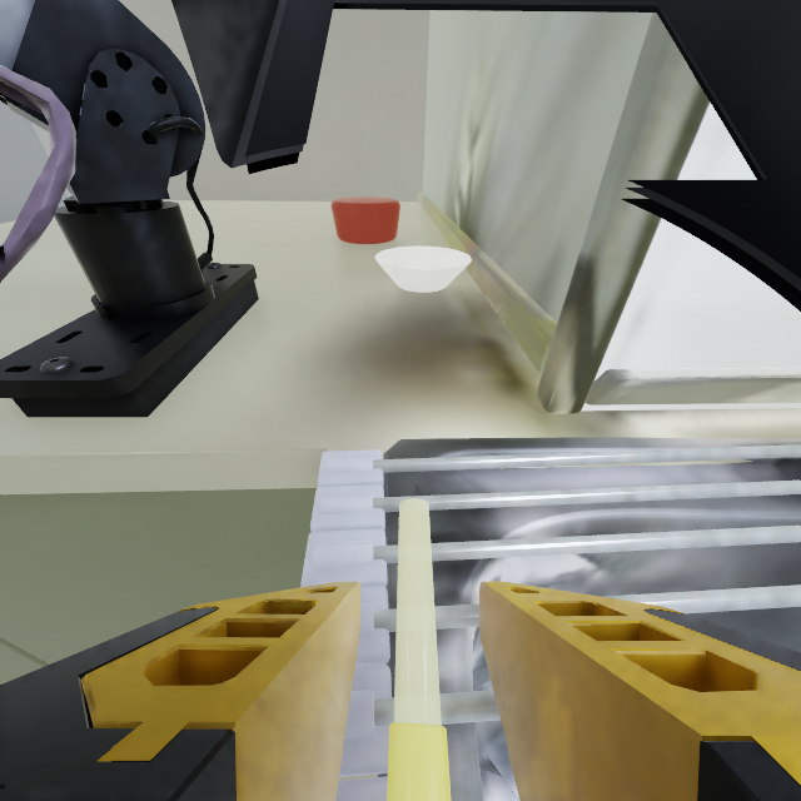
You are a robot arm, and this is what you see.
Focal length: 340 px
[INFO] lateral and vertical TCP move to the spot at pixel (112, 102) (cm; use signs: + is right and down): [-13.6, -18.3]
[INFO] the spot at pixel (781, 547) horizontal side vs hand: right
[INFO] the spot at pixel (612, 496) lateral displacement from the jaws (cm; use signs: + is right): +7.9
[INFO] vertical error from the tool axis to the white bowl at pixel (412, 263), wrist view (cm; positive means down): -19.0
